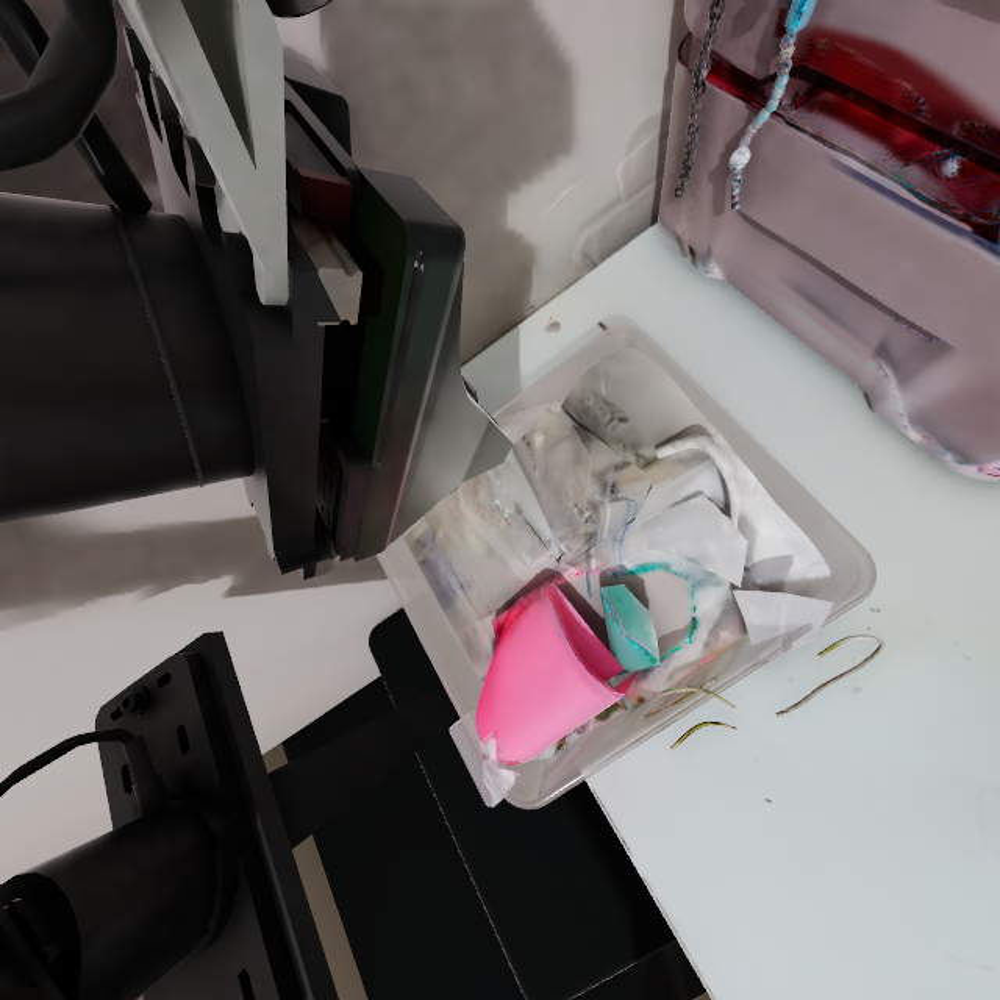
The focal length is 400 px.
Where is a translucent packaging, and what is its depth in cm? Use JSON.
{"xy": [717, 557], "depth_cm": 16.3}
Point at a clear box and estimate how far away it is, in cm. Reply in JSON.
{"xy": [461, 675], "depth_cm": 17.9}
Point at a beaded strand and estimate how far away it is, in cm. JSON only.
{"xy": [799, 13], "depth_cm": 10.4}
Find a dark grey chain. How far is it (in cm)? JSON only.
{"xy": [703, 60], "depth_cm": 13.2}
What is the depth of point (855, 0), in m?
0.106
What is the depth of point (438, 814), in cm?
103.5
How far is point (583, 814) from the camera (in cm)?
51.3
